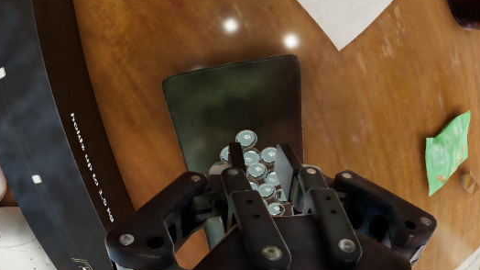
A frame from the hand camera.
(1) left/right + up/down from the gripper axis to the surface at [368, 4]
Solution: 113 mm right; 114 mm up
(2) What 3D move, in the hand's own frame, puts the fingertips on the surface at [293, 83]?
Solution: 31 mm right; 43 mm up; 32 mm forward
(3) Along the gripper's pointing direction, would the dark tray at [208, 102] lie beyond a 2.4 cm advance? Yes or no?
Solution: yes
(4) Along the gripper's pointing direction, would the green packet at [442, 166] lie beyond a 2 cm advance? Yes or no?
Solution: yes
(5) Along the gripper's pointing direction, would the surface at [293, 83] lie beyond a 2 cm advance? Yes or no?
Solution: yes
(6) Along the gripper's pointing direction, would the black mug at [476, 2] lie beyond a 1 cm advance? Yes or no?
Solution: yes
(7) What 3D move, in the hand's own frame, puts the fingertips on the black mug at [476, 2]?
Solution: 231 mm right; 140 mm up; 20 mm forward
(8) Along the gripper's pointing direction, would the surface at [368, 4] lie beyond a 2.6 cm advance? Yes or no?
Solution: yes
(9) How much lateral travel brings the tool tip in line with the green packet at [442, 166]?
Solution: 238 mm right
